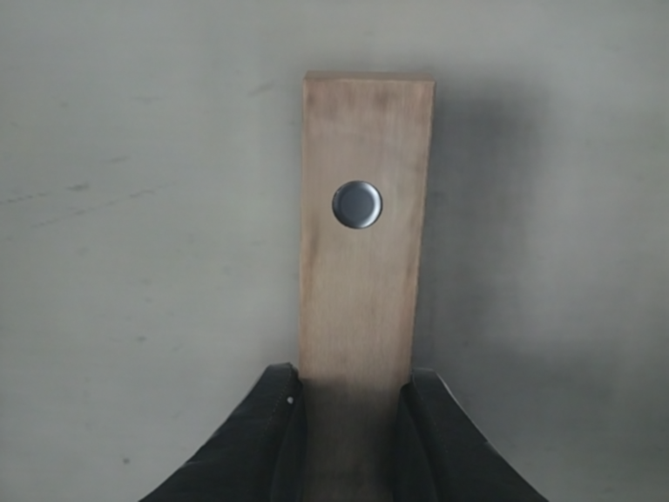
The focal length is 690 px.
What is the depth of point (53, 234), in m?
0.135
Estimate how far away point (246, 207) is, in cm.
13.1
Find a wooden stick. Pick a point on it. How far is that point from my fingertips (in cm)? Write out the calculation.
Where the fingertips would meet: at (351, 408), depth ≈ 12.0 cm
Wooden stick: at (348, 226), depth ≈ 9.9 cm
Forward = object depth - fingertip depth = 9.9 - 12.0 = -2.1 cm
Right of the fingertips ≈ -0.1 cm
Down from the fingertips ≈ -3.1 cm
Total distance = √(forward² + right² + down²) = √((-2.1)² + (-0.1)² + (-3.1)²) = 3.7 cm
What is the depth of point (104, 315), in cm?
14.2
